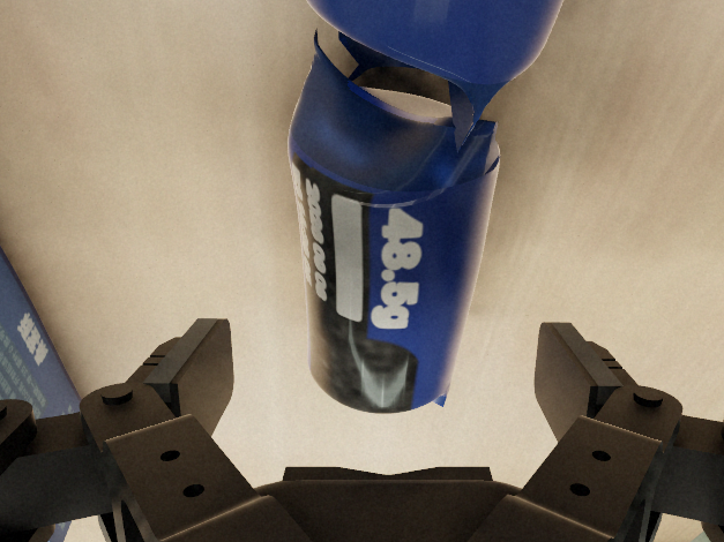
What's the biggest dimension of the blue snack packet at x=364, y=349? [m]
I make the blue snack packet at x=364, y=349 about 0.085 m.
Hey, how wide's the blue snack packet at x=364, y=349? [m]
I'd say 0.043 m.
